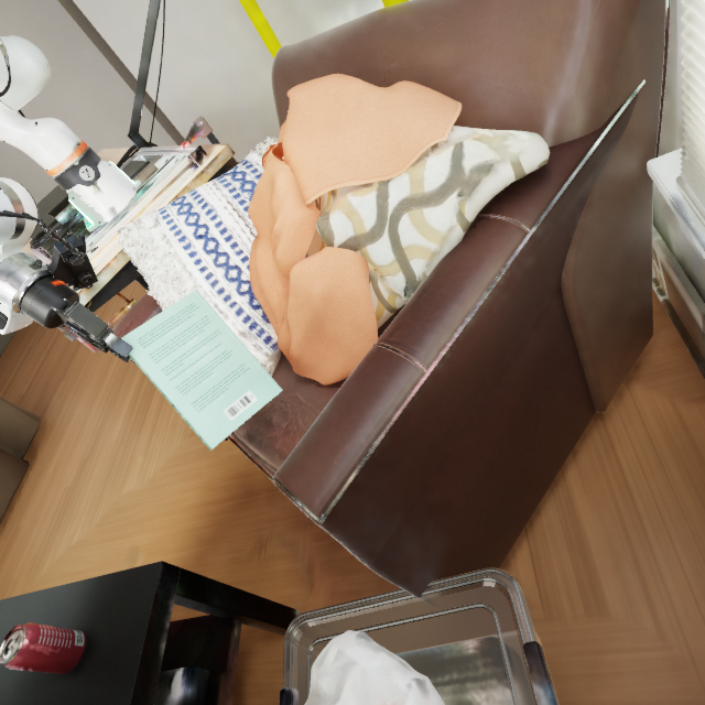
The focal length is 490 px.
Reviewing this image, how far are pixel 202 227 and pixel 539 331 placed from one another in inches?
28.57

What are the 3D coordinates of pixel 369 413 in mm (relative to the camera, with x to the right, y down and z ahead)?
(22, 77, 623)

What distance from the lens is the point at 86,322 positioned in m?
0.76

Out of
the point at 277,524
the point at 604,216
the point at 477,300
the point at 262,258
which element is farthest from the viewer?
the point at 277,524

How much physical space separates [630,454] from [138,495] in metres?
1.61

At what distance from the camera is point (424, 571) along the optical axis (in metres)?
0.82

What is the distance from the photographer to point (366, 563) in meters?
0.70

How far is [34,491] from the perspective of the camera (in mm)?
2188

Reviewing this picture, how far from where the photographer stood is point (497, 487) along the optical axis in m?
0.91

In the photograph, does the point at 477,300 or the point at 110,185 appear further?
the point at 110,185

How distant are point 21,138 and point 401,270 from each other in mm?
943

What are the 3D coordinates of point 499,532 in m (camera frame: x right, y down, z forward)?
(0.290, 0.355, 0.974)

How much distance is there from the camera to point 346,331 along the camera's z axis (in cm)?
84.3

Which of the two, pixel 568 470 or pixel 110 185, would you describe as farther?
pixel 110 185

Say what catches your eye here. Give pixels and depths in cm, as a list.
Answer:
- orange towel (315, 130): 81.7 cm
- red soda can (53, 651): 84.4 cm
- teal book (241, 387): 85.6 cm
- barrier post (260, 23): 218.2 cm

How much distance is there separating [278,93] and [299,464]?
0.96 metres

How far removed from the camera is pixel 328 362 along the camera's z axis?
0.90 metres

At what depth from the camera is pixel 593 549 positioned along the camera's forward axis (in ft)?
3.33
